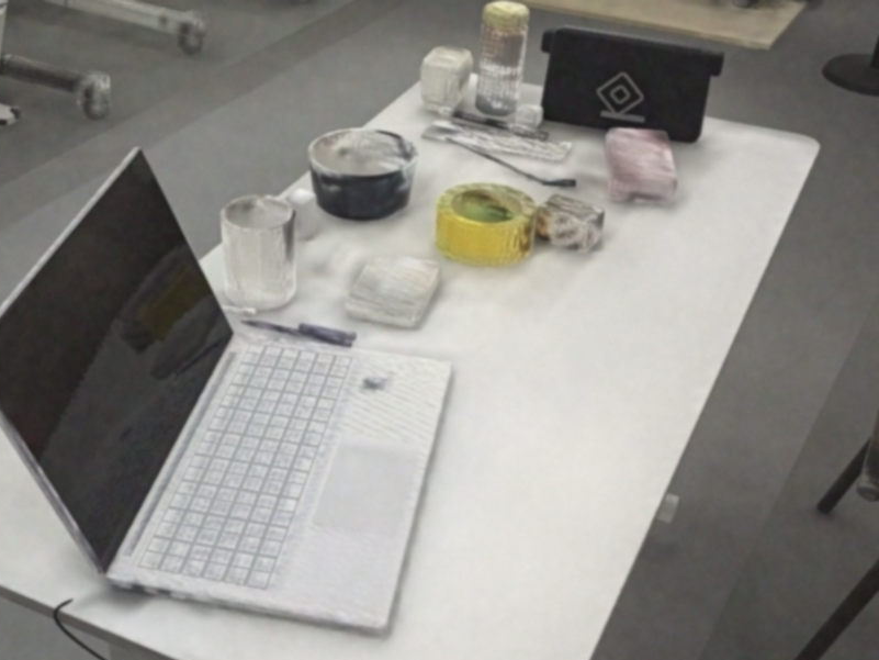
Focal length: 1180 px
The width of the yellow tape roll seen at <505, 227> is 0.12 m.
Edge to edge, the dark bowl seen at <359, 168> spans 0.13 m.
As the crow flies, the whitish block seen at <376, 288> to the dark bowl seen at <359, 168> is 0.31 m.
